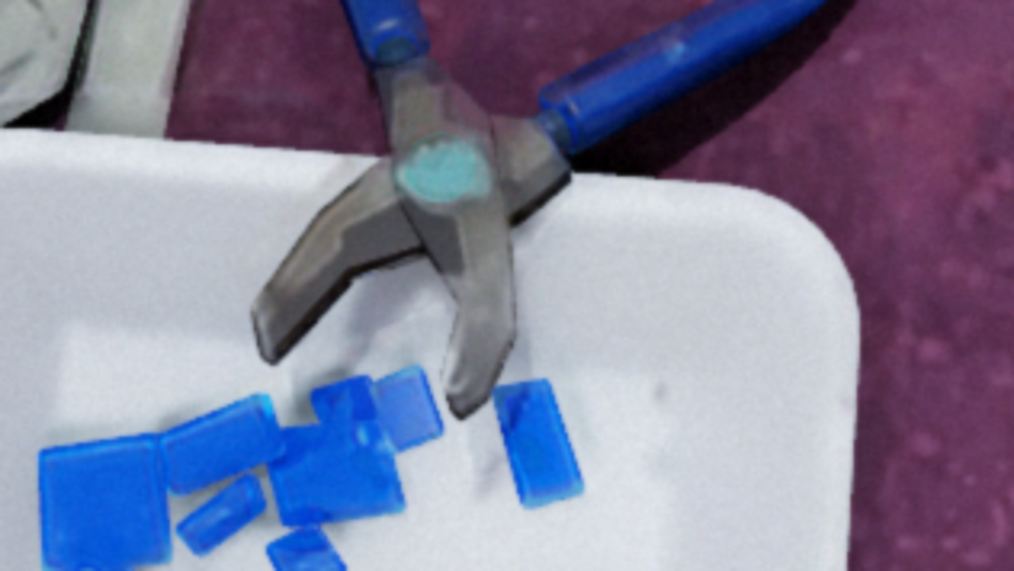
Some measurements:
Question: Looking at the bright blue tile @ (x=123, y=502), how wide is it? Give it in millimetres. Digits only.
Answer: 21

